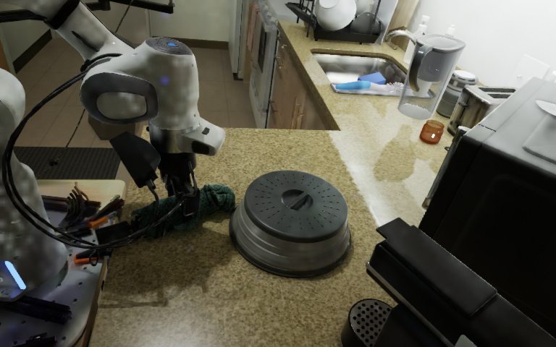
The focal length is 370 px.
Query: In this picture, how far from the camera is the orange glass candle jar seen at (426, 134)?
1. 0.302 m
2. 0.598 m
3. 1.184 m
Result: 3
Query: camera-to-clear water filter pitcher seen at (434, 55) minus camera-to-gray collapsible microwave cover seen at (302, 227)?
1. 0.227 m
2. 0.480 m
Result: 2
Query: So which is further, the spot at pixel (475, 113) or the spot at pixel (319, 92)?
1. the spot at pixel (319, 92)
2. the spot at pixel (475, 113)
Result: 1
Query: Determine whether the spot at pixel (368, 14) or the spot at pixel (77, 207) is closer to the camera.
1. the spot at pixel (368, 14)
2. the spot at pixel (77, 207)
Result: 2
